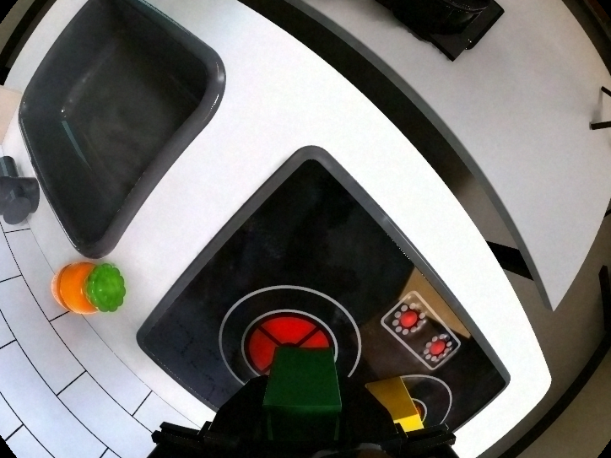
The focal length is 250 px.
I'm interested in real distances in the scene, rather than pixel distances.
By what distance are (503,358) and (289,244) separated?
0.208 metres

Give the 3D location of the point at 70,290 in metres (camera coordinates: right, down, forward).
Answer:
(-0.149, 0.039, 0.109)

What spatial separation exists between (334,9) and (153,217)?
0.999ft

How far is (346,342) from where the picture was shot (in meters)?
0.145

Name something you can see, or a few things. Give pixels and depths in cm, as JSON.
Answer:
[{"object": "green block", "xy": [298, 385], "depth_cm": 8.0}, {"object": "carrot", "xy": [57, 296], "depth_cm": 11.3}]

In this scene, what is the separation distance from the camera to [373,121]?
0.439ft

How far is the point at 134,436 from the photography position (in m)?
0.110

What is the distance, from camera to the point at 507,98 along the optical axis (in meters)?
0.236

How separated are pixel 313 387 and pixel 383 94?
0.762 metres

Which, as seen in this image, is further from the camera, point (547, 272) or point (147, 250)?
point (547, 272)

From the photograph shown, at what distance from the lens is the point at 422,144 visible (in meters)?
0.666

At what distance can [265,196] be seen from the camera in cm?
13.6

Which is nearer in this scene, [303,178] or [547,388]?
[303,178]

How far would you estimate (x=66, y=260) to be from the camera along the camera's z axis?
147mm

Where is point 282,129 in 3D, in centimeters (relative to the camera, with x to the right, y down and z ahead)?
(-1.3, -5.6, 13.5)

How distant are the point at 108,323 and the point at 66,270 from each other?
6.0 cm

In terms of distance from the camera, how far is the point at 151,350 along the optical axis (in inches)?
5.87

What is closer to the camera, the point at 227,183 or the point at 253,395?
the point at 253,395
